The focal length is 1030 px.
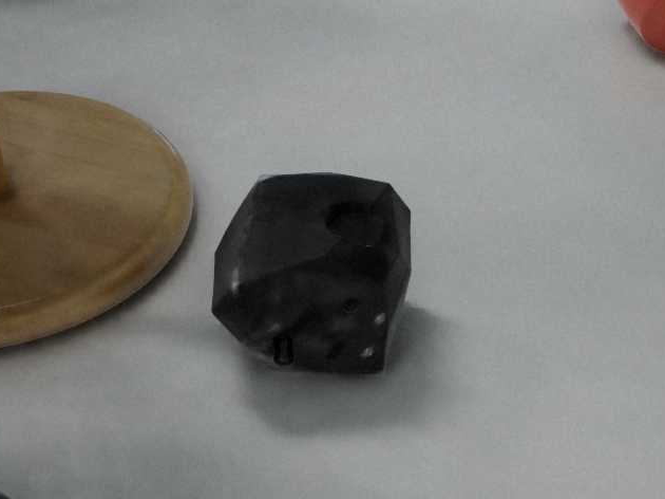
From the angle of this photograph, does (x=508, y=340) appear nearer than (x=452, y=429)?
No

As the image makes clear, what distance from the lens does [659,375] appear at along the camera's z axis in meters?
0.362

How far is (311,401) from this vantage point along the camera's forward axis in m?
0.350

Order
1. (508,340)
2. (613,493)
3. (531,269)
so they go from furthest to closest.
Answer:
(531,269) > (508,340) > (613,493)

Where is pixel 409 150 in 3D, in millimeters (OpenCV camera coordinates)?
(35, -45, 471)

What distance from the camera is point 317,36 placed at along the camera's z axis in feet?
1.820

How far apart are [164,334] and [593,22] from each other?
324mm

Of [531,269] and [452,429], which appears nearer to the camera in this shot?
[452,429]

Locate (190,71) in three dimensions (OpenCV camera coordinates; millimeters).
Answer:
(-71, -89, 524)

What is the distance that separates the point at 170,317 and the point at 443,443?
0.114m

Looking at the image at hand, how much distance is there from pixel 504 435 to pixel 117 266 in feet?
0.503

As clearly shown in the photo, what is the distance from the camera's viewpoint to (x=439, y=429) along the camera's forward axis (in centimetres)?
34.1

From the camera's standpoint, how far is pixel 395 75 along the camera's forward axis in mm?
524

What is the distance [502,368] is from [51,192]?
0.632 feet

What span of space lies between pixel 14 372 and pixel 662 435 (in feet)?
0.730

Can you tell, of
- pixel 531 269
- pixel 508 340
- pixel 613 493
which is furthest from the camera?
pixel 531 269

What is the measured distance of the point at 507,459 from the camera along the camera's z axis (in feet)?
1.087

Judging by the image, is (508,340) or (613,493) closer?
(613,493)

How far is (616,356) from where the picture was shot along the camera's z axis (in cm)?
36.9

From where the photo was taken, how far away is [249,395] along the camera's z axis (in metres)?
0.352

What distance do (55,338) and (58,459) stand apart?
0.187 ft

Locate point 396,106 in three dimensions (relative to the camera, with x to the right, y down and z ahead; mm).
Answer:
(31, -69, 501)

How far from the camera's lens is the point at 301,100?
1.651ft
